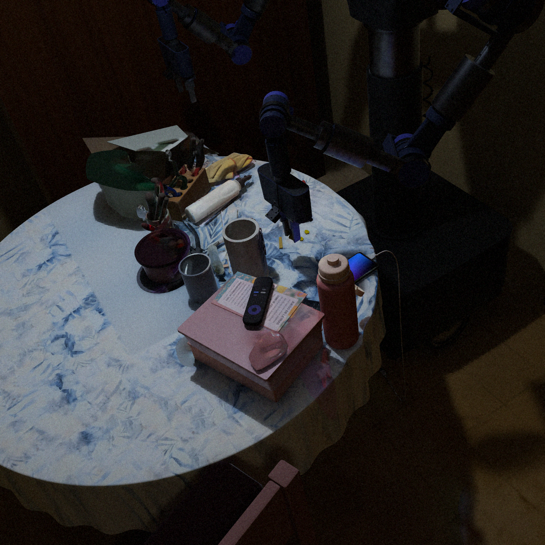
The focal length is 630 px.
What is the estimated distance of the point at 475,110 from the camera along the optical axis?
220.8cm

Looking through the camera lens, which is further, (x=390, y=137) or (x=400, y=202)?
(x=400, y=202)

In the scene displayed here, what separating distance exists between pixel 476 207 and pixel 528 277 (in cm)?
40.2

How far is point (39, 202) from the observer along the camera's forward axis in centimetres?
311.7

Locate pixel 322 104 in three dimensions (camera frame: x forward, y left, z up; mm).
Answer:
(3202, -257, 857)

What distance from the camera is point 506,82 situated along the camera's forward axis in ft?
6.620

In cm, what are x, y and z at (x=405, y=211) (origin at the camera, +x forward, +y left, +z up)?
(204.8, -43.3, 19.8)

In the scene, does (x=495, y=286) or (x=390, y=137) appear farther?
(x=495, y=286)

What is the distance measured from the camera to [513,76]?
198.1cm

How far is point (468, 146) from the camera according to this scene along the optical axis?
91.87 inches

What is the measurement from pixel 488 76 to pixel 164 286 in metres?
0.928

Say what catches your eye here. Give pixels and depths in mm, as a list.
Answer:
- white bottle (194,212): 1802 mm
- yellow cloth rag (229,163): 1954 mm
- pink water bottle (337,328): 1368 mm
- grey cylindrical container (248,251): 1531 mm
- grey cup (201,276): 1528 mm
- pink storage box (222,326): 1361 mm

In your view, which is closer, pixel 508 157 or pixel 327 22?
pixel 508 157

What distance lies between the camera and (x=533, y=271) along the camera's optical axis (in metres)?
2.325

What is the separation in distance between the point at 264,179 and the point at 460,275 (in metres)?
0.872

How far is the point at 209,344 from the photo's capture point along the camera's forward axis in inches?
52.37

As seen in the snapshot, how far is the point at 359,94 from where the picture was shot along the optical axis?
9.330ft

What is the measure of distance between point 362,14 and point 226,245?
705 millimetres
